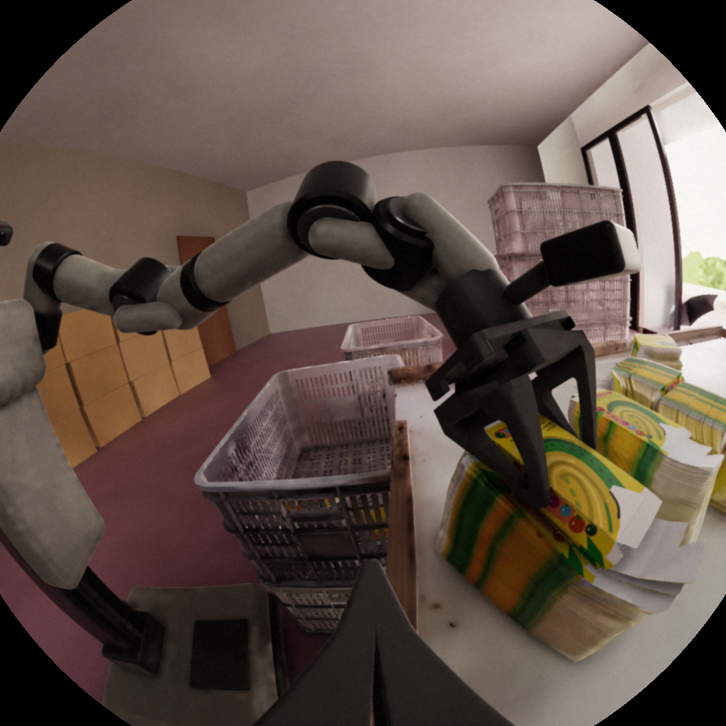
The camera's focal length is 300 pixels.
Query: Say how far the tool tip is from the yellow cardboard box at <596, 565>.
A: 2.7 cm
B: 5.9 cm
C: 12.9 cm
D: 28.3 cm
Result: C
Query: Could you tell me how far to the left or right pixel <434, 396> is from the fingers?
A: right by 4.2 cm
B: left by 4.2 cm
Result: A
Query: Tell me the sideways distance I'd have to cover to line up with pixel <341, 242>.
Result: Left by 1.6 cm
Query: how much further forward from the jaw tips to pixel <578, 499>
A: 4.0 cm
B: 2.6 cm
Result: A
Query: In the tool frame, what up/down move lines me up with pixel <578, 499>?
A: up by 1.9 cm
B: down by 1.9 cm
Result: B
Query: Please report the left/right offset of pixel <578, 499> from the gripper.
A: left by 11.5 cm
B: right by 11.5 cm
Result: B
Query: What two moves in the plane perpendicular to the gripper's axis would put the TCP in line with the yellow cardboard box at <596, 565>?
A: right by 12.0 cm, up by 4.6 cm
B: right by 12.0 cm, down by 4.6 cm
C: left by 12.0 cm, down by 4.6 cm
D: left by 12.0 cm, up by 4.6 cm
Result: B
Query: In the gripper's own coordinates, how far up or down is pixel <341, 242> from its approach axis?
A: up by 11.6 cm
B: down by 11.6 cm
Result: A
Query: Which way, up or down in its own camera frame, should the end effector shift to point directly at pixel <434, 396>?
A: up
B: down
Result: A
